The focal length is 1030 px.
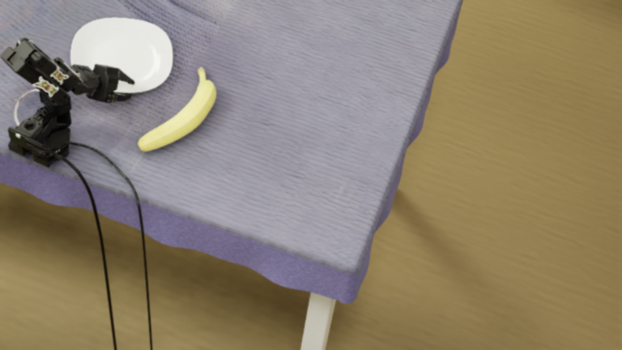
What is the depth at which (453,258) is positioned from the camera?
8.874 feet

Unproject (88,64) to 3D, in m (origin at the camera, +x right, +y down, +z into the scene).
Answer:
(-0.434, -0.216, 2.009)

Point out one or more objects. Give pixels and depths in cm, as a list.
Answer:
- yellow banana (194,107): 192.2 cm
- purple tablecloth (338,283): 182.6 cm

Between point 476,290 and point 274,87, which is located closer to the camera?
point 274,87

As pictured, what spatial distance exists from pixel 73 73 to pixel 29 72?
0.328 ft

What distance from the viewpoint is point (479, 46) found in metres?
3.20

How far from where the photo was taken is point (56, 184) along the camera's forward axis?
1.89 metres

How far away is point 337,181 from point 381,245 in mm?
841

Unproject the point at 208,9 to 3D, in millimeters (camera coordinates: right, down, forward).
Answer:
(-213, -345, 2141)

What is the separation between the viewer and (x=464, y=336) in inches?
100.93

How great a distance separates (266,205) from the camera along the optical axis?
1.85 m

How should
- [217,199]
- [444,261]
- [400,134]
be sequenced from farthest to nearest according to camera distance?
[444,261] → [400,134] → [217,199]

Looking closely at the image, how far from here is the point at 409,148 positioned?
2920 mm

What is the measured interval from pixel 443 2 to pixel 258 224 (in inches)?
28.15

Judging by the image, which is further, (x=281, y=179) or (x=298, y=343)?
(x=298, y=343)

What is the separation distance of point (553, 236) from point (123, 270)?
114.5cm

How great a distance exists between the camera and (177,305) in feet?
8.34

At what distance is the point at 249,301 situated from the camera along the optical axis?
256.8cm
